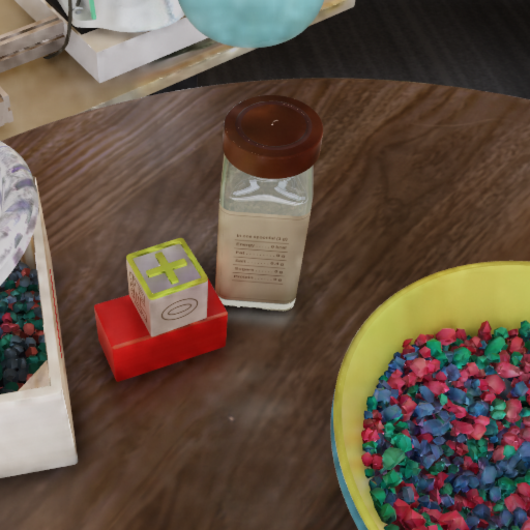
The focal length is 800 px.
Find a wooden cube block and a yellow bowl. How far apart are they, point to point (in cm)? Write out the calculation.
Wooden cube block: pixel (162, 300), depth ≈ 35.9 cm
Yellow bowl: pixel (484, 294), depth ≈ 35.3 cm
Difference across the image ≈ 14.3 cm
Depth difference = 35.9 − 35.3 = 0.6 cm
Straight-line distance = √(difference across the image² + depth difference²) = √(14.3² + 0.6²) = 14.3 cm
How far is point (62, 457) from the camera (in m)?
0.36
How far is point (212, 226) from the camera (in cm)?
46.5
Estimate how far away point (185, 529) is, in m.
0.35
